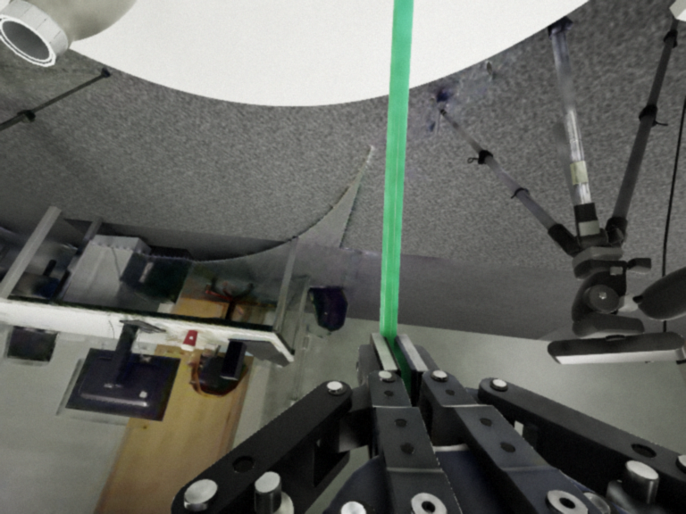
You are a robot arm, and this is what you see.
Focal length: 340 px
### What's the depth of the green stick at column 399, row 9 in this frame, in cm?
The depth is 13.2cm.

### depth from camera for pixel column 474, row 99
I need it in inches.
I'd estimate 51.9in.

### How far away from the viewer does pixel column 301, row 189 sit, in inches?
76.7in.

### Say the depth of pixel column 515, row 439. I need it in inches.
3.2in or so.

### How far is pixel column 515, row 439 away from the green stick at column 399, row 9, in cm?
15.1cm or so.

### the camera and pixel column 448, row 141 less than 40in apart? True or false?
False

